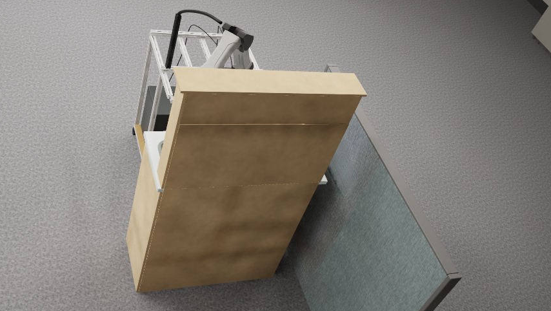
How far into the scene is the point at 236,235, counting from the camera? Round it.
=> 2.4 metres
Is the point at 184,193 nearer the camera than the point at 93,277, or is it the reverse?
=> the point at 184,193
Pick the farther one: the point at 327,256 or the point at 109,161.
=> the point at 109,161
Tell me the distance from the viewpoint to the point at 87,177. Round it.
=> 2.8 metres
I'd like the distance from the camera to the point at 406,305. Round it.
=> 2.0 metres
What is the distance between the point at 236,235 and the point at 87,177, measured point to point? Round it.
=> 0.9 metres
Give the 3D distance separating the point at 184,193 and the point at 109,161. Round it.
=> 1.0 metres
